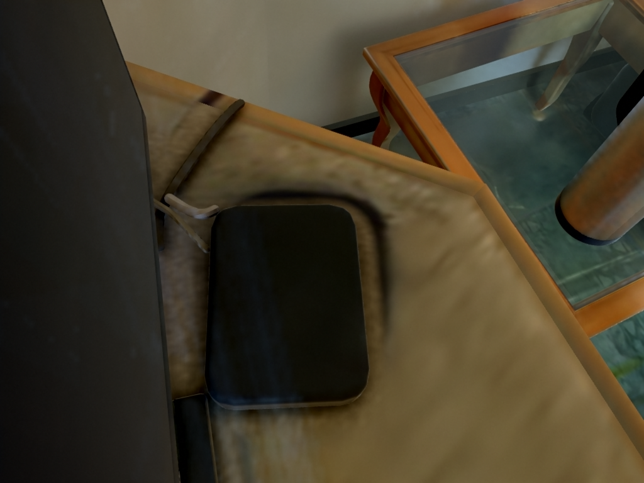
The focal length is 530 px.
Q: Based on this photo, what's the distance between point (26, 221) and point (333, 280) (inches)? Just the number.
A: 10
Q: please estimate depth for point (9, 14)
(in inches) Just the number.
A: 7
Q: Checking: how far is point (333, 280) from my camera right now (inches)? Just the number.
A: 15
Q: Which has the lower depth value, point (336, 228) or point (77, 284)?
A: point (77, 284)
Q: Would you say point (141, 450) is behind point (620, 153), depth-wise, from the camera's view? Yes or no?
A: No
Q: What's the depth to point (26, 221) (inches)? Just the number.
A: 6
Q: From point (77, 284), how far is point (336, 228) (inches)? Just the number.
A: 9
